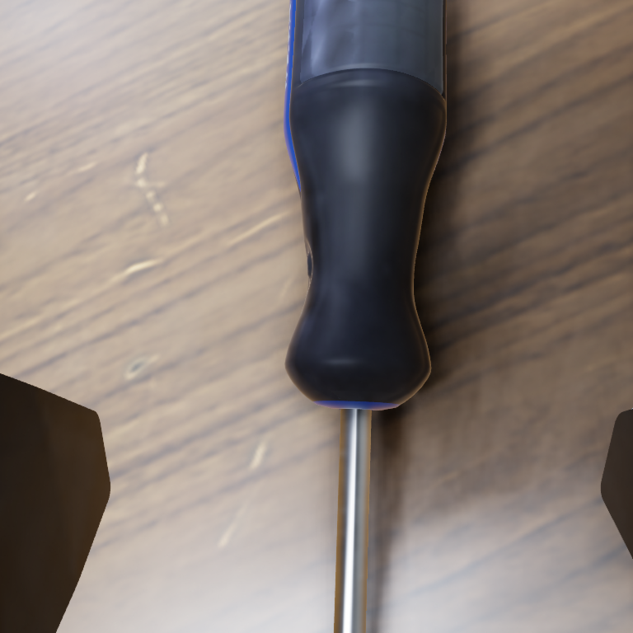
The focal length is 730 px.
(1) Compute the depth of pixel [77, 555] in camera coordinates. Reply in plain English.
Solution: Roughly 75mm.
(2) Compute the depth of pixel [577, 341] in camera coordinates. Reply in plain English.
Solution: Roughly 152mm.
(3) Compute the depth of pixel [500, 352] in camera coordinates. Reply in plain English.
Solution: Roughly 154mm.
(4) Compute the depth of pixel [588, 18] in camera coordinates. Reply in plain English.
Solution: Roughly 166mm.
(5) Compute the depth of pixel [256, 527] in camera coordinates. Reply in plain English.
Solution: Roughly 156mm.
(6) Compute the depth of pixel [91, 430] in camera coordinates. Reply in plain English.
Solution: Roughly 79mm.
